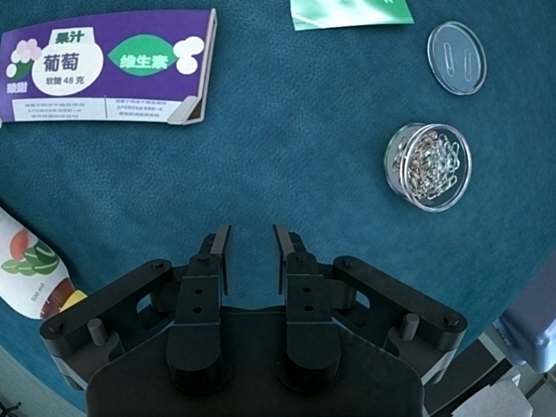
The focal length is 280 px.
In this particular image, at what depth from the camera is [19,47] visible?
123 mm

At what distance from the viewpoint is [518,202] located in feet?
0.739

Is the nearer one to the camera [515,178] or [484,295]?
[515,178]

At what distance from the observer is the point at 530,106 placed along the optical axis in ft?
0.640

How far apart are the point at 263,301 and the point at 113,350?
6.61 inches

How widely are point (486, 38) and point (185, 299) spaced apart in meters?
0.294

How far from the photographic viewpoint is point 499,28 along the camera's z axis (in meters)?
0.170

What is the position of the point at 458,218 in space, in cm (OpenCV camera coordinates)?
(16.3, 1.1, 22.1)

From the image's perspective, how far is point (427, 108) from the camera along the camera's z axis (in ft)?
0.622

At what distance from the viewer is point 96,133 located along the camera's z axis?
0.571 feet

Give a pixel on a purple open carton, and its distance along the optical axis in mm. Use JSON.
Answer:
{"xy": [168, 73], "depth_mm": 148}

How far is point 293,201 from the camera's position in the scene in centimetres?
20.3

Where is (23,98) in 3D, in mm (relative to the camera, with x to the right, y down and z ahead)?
(-188, -79, 138)

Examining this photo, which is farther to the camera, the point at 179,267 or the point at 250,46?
the point at 250,46

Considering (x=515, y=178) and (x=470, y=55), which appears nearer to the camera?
(x=470, y=55)

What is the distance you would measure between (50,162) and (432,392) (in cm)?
60.4

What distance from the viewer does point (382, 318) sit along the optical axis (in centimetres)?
8.9

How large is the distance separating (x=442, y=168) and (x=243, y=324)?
17.5 cm

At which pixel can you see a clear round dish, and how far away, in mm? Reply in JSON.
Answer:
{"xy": [461, 38], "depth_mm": 171}
